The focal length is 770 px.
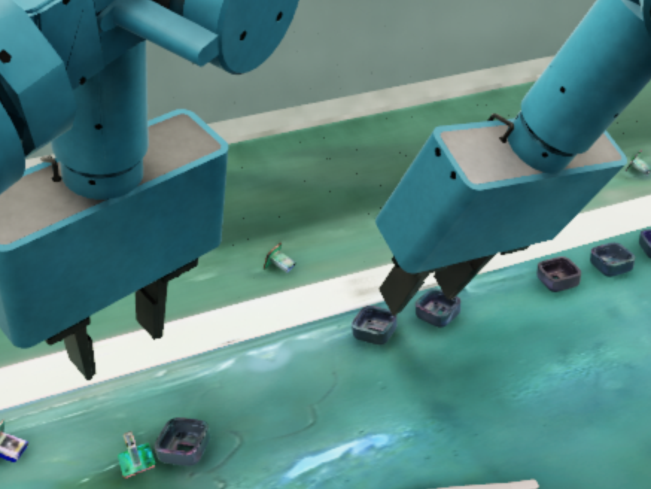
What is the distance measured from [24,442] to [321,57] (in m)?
0.606

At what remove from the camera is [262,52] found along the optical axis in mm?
315

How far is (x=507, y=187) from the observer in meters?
0.425

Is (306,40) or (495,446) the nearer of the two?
(495,446)

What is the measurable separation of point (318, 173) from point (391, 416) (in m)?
0.383

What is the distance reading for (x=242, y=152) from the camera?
36.62 inches

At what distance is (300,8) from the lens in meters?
0.945

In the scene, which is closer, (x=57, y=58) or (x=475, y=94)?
(x=57, y=58)

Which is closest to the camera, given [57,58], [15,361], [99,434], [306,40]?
[57,58]

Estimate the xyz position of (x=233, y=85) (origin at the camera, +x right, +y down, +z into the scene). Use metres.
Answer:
(-0.115, -0.198, 0.970)

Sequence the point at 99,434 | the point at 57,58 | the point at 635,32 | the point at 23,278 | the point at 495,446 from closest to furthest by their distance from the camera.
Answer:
the point at 57,58 < the point at 635,32 < the point at 23,278 < the point at 495,446 < the point at 99,434

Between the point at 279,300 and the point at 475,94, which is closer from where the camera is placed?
the point at 279,300

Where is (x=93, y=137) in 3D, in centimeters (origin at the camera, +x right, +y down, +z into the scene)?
(-11.1, -5.1, 37.9)

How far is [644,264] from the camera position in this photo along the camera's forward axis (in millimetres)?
671

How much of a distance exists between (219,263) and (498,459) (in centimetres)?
33.8

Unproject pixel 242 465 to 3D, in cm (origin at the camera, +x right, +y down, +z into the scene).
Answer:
(-5.6, 14.9, 52.7)

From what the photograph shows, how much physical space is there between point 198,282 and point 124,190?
30.6 centimetres

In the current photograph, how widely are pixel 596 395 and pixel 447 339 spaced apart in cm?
12.3

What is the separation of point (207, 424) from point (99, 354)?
0.126m

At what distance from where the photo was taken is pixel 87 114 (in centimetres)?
36.8

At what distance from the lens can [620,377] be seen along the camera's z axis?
560 mm

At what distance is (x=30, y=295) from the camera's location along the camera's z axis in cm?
41.5

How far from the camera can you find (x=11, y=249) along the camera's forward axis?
38.4 centimetres
